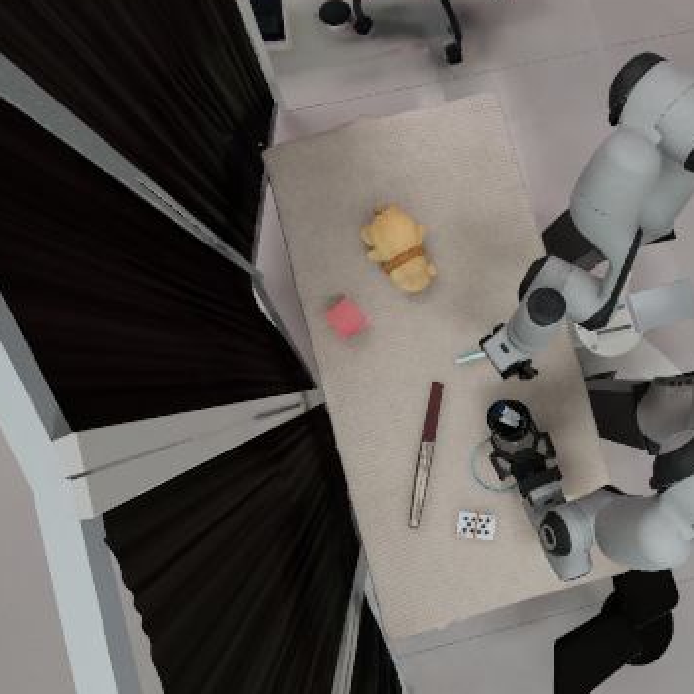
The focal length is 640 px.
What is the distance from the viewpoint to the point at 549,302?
107.7cm

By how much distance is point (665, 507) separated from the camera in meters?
0.89

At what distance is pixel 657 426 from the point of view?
1383mm

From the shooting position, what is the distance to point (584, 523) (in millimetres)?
1198

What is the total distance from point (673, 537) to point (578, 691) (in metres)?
0.96

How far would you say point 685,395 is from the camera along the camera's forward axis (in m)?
1.31

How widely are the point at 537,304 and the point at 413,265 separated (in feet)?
1.38

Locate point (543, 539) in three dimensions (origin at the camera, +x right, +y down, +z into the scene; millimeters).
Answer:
(400, 383, 1268)

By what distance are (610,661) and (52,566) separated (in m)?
1.59

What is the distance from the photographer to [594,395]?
175.0cm

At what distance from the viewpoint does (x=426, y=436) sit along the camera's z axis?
58.86 inches

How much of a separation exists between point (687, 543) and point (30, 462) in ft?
2.74

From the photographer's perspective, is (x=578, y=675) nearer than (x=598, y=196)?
No

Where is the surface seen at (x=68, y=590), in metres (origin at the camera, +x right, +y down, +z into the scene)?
(-0.175, 0.156, 0.472)

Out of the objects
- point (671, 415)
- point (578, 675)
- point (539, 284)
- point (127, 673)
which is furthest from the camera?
point (578, 675)

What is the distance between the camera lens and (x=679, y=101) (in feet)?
2.68

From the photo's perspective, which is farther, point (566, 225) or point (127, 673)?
point (566, 225)
